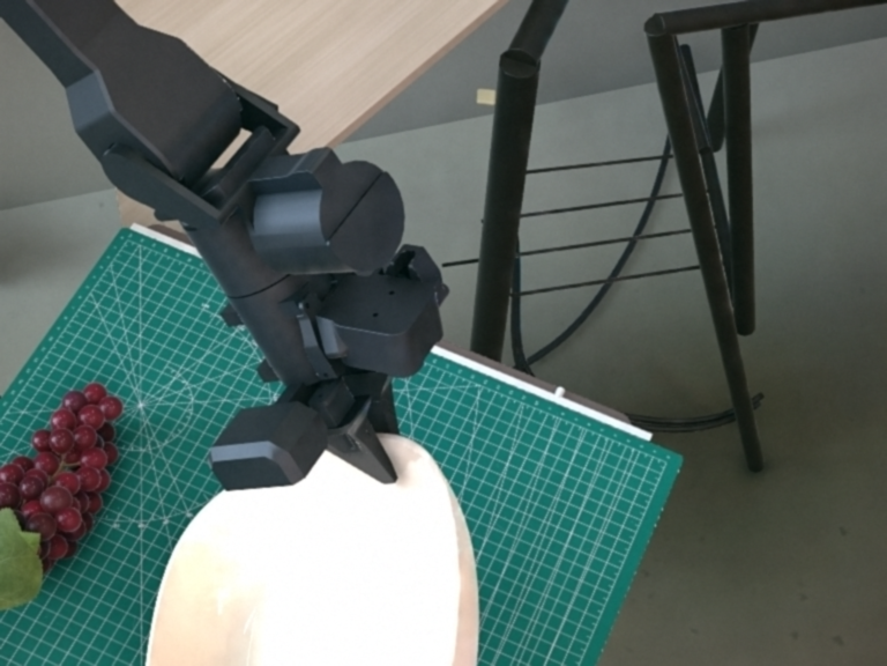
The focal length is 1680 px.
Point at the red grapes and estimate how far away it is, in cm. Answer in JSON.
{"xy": [66, 503], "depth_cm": 107.4}
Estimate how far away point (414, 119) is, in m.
2.287
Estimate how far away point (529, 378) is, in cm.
121.2
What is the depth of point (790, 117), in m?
2.325
